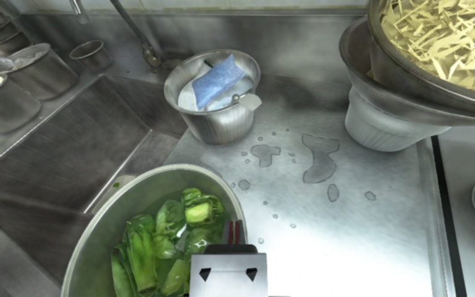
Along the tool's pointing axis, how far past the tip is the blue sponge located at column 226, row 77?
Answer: The gripper's remaining advance to be level with the blue sponge located at column 226, row 77 is 0.20 meters.
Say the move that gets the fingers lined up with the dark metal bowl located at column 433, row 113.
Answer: The gripper is lined up with the dark metal bowl located at column 433, row 113 once it moves 0.22 meters to the right and 0.11 meters up.
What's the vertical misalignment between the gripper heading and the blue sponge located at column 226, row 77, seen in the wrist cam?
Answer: In tool coordinates, the vertical delta from the gripper's pointing axis to the blue sponge located at column 226, row 77 is 0.18 meters up.
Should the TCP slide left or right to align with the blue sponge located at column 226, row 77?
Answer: Compared with the jaws, the blue sponge located at column 226, row 77 is off to the left.
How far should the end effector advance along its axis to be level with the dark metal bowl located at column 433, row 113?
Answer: Ignoring sideways offset, the dark metal bowl located at column 433, row 113 is ahead of the fingertips along the approach axis by 0.05 meters.
